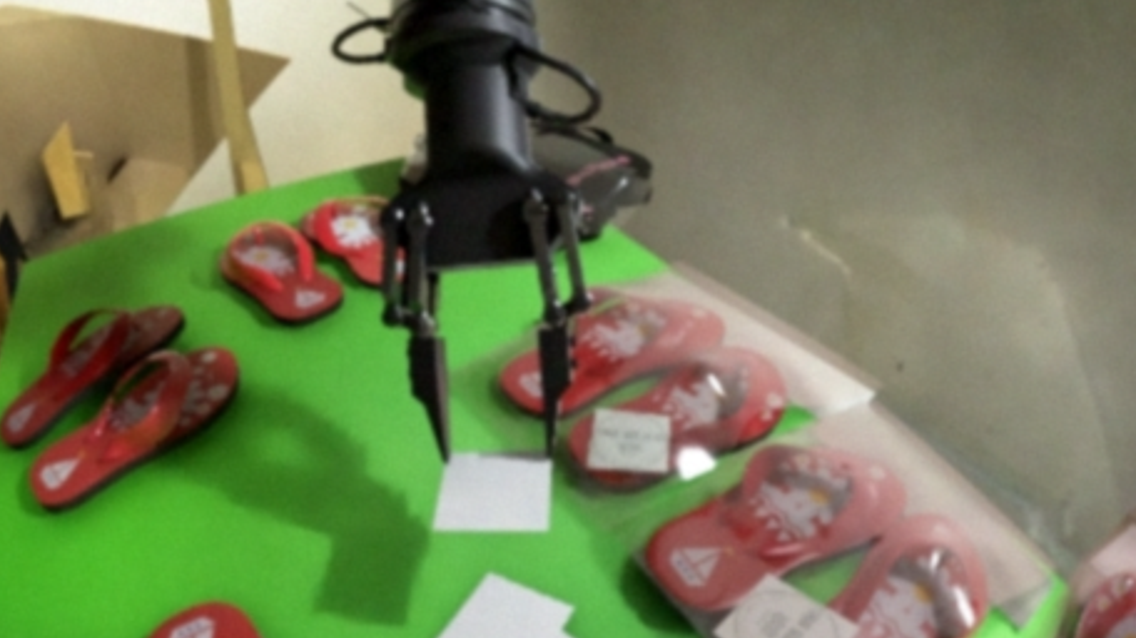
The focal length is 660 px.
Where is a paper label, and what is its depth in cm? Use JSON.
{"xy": [504, 484], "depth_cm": 28.7}
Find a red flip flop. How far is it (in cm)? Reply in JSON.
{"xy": [118, 437], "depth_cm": 35.1}
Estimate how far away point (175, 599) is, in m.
0.295
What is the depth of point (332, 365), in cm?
45.0
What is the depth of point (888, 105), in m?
0.686
